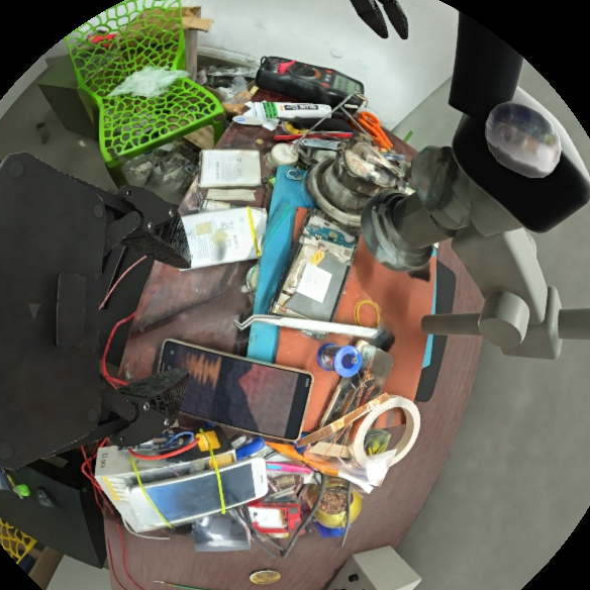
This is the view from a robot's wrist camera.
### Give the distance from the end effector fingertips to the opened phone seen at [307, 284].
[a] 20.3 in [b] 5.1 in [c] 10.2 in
b

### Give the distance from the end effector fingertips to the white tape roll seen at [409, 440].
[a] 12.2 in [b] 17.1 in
a

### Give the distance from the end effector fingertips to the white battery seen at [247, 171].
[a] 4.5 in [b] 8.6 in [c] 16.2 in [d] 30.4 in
b

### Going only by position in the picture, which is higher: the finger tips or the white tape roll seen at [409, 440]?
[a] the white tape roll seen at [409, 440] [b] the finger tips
b

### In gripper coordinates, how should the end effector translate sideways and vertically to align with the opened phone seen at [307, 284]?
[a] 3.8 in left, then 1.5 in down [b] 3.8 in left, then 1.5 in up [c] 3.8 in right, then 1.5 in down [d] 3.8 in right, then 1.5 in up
d

